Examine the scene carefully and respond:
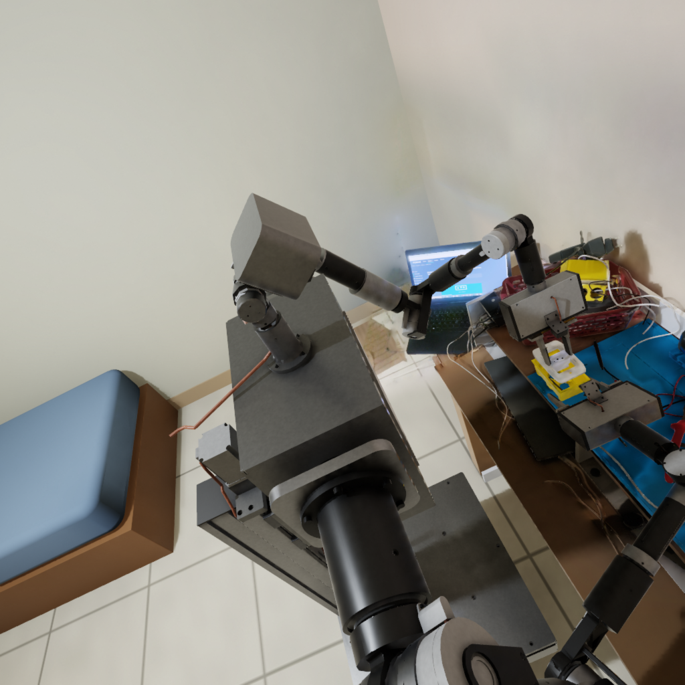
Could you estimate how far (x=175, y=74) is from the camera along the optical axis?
1.70 metres

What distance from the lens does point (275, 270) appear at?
1.471 feet

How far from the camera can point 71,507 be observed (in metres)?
1.78

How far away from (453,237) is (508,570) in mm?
1551

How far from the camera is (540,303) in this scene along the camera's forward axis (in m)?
0.86

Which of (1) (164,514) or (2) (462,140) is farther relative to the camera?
(1) (164,514)

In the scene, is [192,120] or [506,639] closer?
[506,639]

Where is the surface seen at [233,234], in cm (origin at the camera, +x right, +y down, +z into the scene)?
(-13.1, -13.0, 51.7)

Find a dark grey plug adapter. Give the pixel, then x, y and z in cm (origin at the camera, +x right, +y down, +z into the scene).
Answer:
(591, 249), at (59.8, -22.5, 103.4)

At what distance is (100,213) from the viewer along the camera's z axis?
193.6 centimetres

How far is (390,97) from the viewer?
195.6 cm

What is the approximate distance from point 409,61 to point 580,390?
1.46 metres

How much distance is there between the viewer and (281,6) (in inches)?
65.05

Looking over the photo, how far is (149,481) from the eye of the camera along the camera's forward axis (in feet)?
7.04

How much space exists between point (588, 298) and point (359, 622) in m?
0.94

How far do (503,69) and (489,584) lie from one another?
140.1 centimetres

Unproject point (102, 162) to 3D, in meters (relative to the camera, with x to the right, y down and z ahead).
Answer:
(-1.014, -0.760, 1.817)

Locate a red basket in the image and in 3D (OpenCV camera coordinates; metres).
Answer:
(621, 312), at (0.621, -0.068, 0.955)

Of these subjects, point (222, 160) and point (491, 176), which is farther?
point (222, 160)
